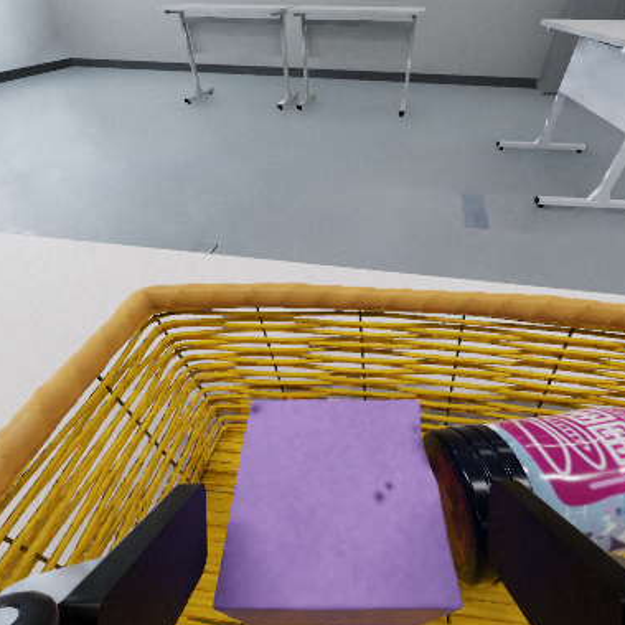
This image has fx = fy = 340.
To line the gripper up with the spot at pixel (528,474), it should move 5.8 cm to the right and 0.1 cm up.
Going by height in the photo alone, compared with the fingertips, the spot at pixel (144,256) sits higher.
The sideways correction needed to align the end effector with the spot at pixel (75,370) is 9.1 cm to the left.
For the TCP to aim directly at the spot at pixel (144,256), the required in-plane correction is 16.6 cm to the left and 10.7 cm up.
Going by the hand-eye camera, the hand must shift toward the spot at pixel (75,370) up.
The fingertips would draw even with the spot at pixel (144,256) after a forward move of 21.1 cm.
